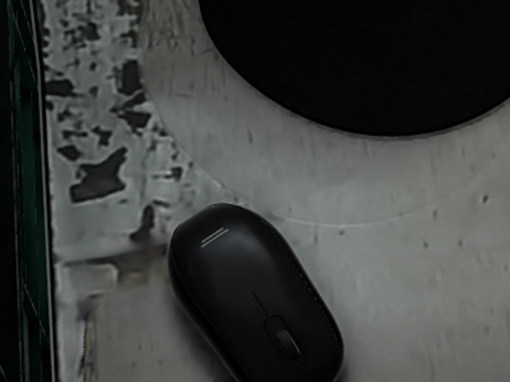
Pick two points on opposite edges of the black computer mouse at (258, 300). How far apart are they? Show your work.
Actual size ≈ 5.6 cm
Opposite edges: (203, 335), (305, 272)
Size in pixels = √((305 − 203)² + (335 − 272)²) = 120 px
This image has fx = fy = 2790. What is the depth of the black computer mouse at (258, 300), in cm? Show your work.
Depth = focal length × actual size / size in pixels = 2790 × 5.6 / 120 = 130.2 cm
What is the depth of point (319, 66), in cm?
136.4
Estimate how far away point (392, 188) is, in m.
1.346
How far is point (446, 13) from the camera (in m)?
1.371
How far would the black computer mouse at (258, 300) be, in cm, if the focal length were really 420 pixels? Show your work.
Depth = focal length × actual size / size in pixels = 420 × 5.6 / 120 = 19.6 cm
